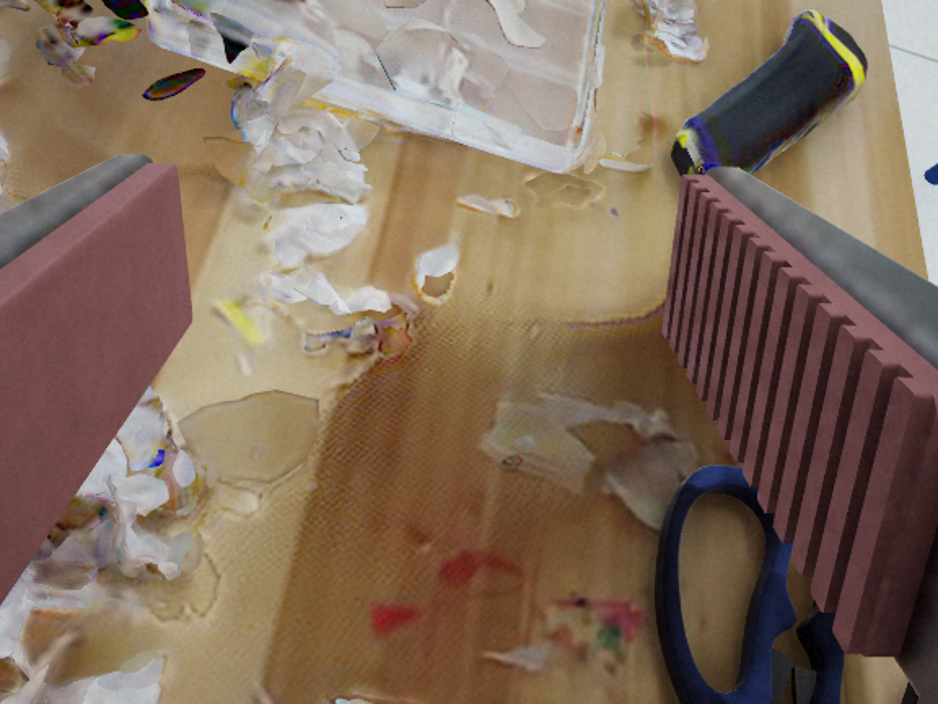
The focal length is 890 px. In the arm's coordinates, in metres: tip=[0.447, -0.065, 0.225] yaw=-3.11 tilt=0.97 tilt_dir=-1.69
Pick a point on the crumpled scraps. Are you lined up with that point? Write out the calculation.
Crumpled scraps: at (679, 25)
Where the gripper would land if lowered vertically: (310, 570)
Error right in the picture ≈ 0.130 m
Error up in the picture ≈ 0.237 m
Picture right, in the arm's axes = (cos(yaw), sin(yaw)) = (cos(-3.11), sin(-3.11)) = (-1.000, -0.032)
Picture up, in the arm's axes = (-sin(yaw), cos(yaw)) = (0.032, -1.000)
Move = error right * picture right + error up * picture up = 0.130 * (-1.000, -0.032) + 0.237 * (0.032, -1.000) = (-0.122, -0.241) m
Goal = tip + move = (0.447, -0.065) + (-0.122, -0.241) = (0.325, -0.306) m
Length of the move = sqrt((-0.122)^2 + (-0.241)^2) = 0.270 m
Lined up (within 0.02 m)? 0.270 >= 0.02, so no
